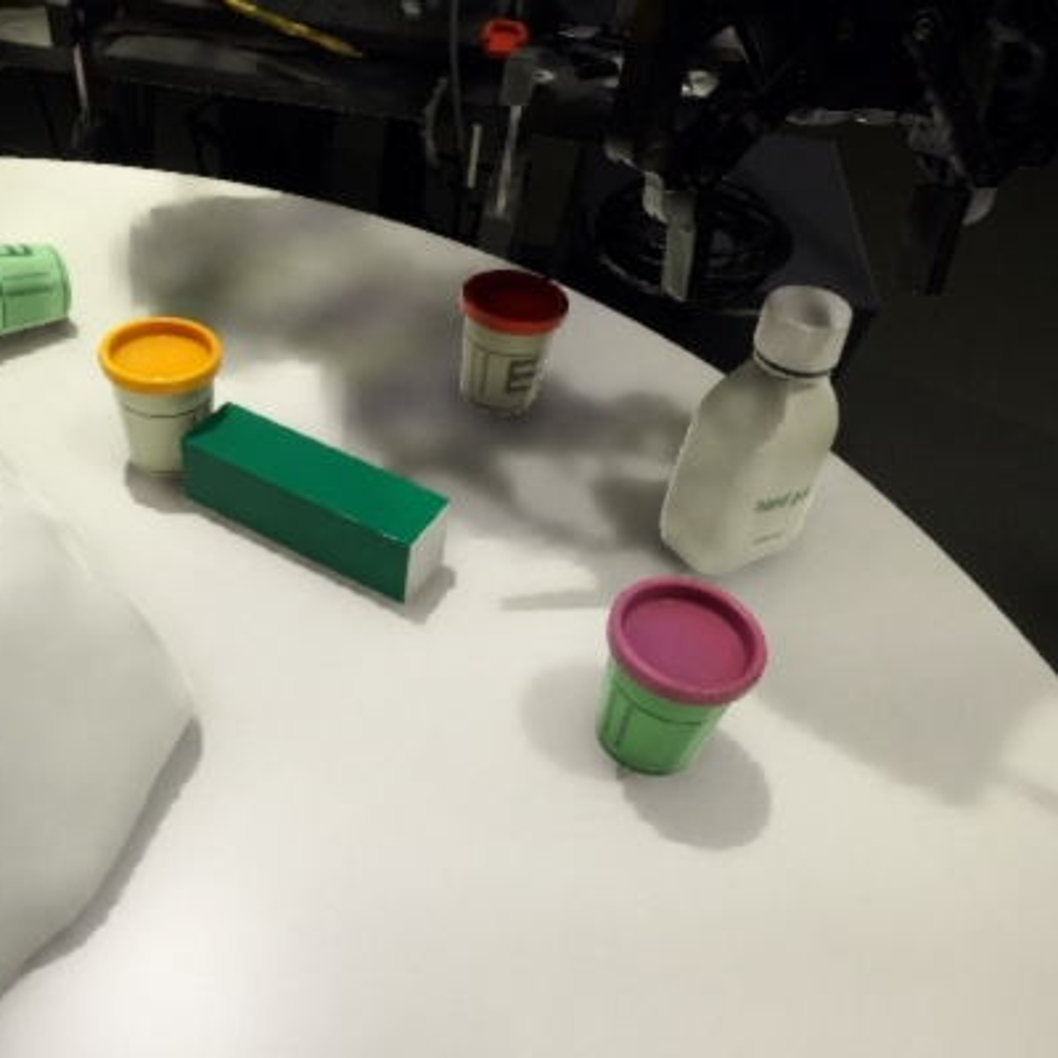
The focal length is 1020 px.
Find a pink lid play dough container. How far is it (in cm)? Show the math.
Pixel: (625, 733)
Endpoints: (597, 701), (700, 746)
Span in the image = sqrt((700 - 597)^2 + (746 - 701)^2) = 112 px
Actual span: about 3.7 cm
Distance from the camera = focal length * actual span / span in the image = 1020 * 3.7 / 112 = 33.7 cm
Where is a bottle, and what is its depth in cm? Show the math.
Pixel: (747, 501)
Endpoints: (685, 441), (814, 490)
Span in the image = sqrt((814 - 685)^2 + (490 - 441)^2) = 138 px
Actual span: about 5.9 cm
Distance from the camera = focal length * actual span / span in the image = 1020 * 5.9 / 138 = 43.6 cm
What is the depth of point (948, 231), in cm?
35.7
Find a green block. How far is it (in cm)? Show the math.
Pixel: (368, 503)
Endpoints: (179, 442), (441, 558)
Span in the image = sqrt((441 - 179)^2 + (558 - 442)^2) = 287 px
Actual span: about 11.8 cm
Distance from the camera = focal length * actual span / span in the image = 1020 * 11.8 / 287 = 41.9 cm
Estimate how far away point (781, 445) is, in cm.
38.5
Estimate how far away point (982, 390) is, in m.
1.837
